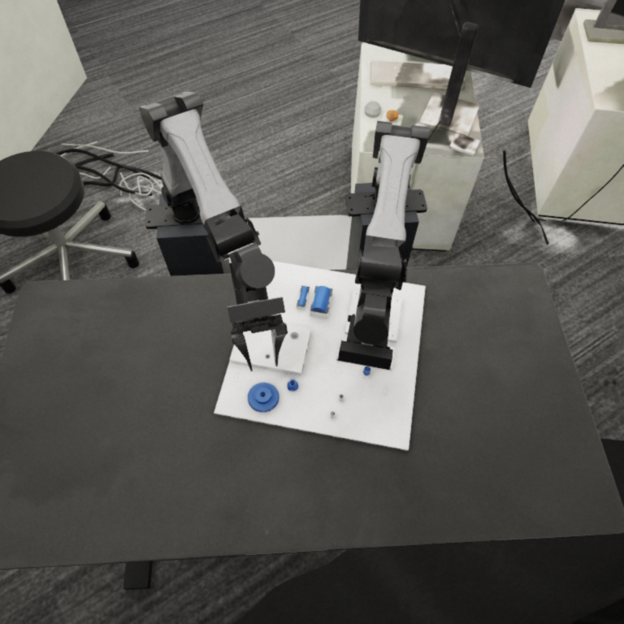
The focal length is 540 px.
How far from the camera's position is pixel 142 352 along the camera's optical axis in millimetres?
1137

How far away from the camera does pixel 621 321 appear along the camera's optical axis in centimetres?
205.5

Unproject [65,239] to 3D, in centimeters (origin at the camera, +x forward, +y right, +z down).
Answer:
(206.8, -94.3, -27.8)

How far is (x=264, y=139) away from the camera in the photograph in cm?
255.5

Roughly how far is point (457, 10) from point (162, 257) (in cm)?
137.1

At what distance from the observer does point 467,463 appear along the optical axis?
1.022m

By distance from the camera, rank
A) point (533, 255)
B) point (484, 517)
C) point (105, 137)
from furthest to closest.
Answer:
point (105, 137)
point (533, 255)
point (484, 517)

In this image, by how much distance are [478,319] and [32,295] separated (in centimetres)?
99.2

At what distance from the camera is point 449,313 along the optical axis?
1194mm

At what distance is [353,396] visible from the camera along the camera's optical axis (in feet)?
3.557

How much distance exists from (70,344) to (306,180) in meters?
1.513

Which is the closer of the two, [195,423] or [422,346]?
[195,423]

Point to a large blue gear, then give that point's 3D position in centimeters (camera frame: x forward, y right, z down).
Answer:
[267,400], at (105.8, -8.7, 17.4)

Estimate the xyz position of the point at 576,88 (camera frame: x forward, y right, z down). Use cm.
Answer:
(203.4, 99.5, -83.9)

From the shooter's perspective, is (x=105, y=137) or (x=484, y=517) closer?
(x=484, y=517)

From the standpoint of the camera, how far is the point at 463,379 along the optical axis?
111.3 centimetres

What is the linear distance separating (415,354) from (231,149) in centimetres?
173.0

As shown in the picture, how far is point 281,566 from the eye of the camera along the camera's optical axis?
1605 mm

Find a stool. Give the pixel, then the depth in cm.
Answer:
(36, 201), 177.0 cm
